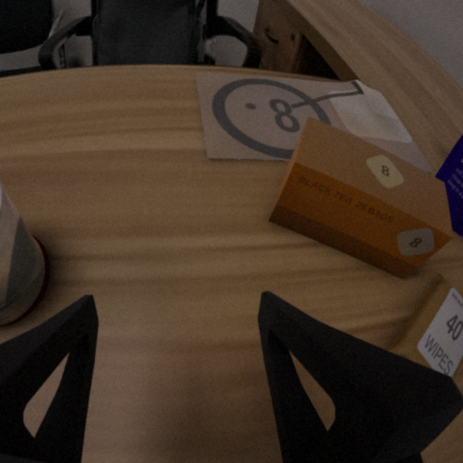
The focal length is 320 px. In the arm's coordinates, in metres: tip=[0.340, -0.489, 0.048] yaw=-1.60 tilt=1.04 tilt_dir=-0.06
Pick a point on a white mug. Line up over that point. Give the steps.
White mug: pixel (1, 296)
Where the gripper would land: (171, 362)
Gap right in the image ~ -0.115 m
Gap up in the image ~ 0.030 m
Image right, in the arm's axes = (cos(yaw), sin(yaw)) = (cos(-1.60), sin(-1.60)) = (-0.029, -1.000)
Image up, in the arm's axes = (-sin(yaw), cos(yaw)) = (1.000, -0.029)
Move = gap right * image right + gap up * image up = -0.115 * (-0.029, -1.000) + 0.030 * (1.000, -0.029) = (0.033, 0.114) m
Goal = tip + move = (0.340, -0.489) + (0.033, 0.114) = (0.373, -0.375) m
Length of the move = sqrt(0.033**2 + 0.114**2) = 0.119 m
Lined up before moving (within 0.02 m)? 0.119 >= 0.02, so no
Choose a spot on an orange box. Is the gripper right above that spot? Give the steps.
Orange box: pixel (387, 195)
Where the gripper would land: (171, 362)
Gap right in the image ~ 0.165 m
Gap up in the image ~ 0.096 m
Image right, in the arm's axes = (cos(yaw), sin(yaw)) = (cos(-1.60), sin(-1.60)) = (-0.029, -1.000)
Image up, in the arm's axes = (-sin(yaw), cos(yaw)) = (1.000, -0.029)
Move = gap right * image right + gap up * image up = 0.165 * (-0.029, -1.000) + 0.096 * (1.000, -0.029) = (0.091, -0.168) m
Goal = tip + move = (0.340, -0.489) + (0.091, -0.168) = (0.431, -0.657) m
Length of the move = sqrt(0.091**2 + (-0.168)**2) = 0.191 m
Lined up (within 0.02 m)? 0.191 >= 0.02, so no
